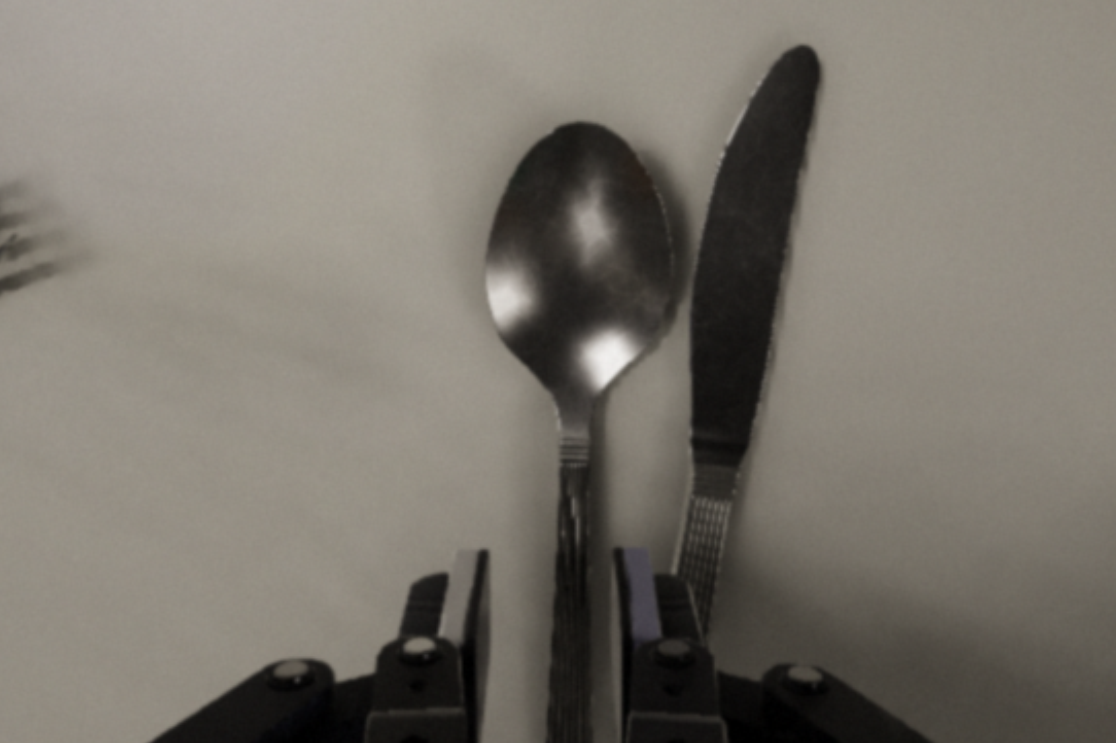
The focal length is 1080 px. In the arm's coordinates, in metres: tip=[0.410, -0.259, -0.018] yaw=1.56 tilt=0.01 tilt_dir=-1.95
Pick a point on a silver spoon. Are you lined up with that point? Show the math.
Silver spoon: pixel (612, 289)
Going straight down, the gripper lands at: (550, 503)
Error right in the image: about 0.013 m
Error up in the image: about 0.051 m
Image right, in the arm's axes = (cos(yaw), sin(yaw)) = (cos(1.56), sin(1.56)) = (0.011, 1.000)
Image up, in the arm's axes = (-sin(yaw), cos(yaw)) = (-1.000, 0.011)
Move = error right * image right + error up * image up = 0.013 * (0.011, 1.000) + 0.051 * (-1.000, 0.011) = (-0.051, 0.014) m
Goal = tip + move = (0.410, -0.259) + (-0.051, 0.014) = (0.359, -0.245) m
Length of the move = sqrt((-0.051)^2 + 0.014^2) = 0.053 m
Lined up (within 0.02 m)? 0.053 >= 0.02, so no
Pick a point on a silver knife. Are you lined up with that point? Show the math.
Silver knife: pixel (760, 161)
Going straight down, the gripper lands at: (550, 503)
Error right in the image: about 0.045 m
Error up in the image: about 0.079 m
Image right, in the arm's axes = (cos(yaw), sin(yaw)) = (cos(1.56), sin(1.56)) = (0.011, 1.000)
Image up, in the arm's axes = (-sin(yaw), cos(yaw)) = (-1.000, 0.011)
Move = error right * image right + error up * image up = 0.045 * (0.011, 1.000) + 0.079 * (-1.000, 0.011) = (-0.079, 0.046) m
Goal = tip + move = (0.410, -0.259) + (-0.079, 0.046) = (0.331, -0.213) m
Length of the move = sqrt((-0.079)^2 + 0.046^2) = 0.091 m
Lined up (within 0.02 m)? 0.091 >= 0.02, so no
